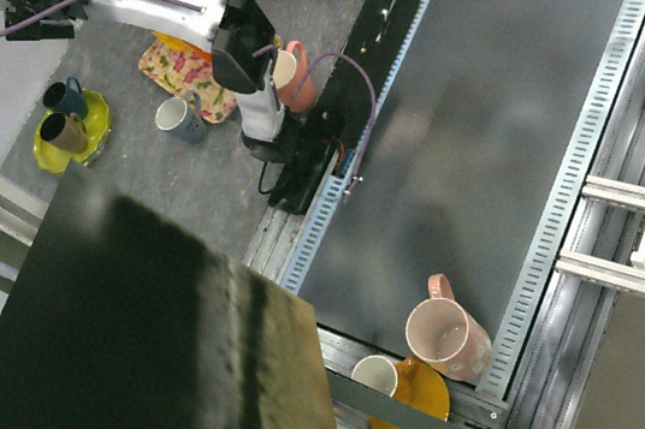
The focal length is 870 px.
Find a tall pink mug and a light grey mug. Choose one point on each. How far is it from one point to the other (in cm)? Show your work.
Tall pink mug: at (466, 344), depth ≈ 112.8 cm
Light grey mug: at (181, 127), depth ≈ 159.5 cm
Offset in the image plane ≈ 52.5 cm
Depth offset = 159.5 - 112.8 = 46.7 cm
Straight-line distance = sqrt(offset in the image plane^2 + depth offset^2) = sqrt(52.5^2 + 46.7^2) = 70.3 cm
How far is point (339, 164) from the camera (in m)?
1.491
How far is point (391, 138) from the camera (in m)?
1.463
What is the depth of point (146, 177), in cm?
168.4
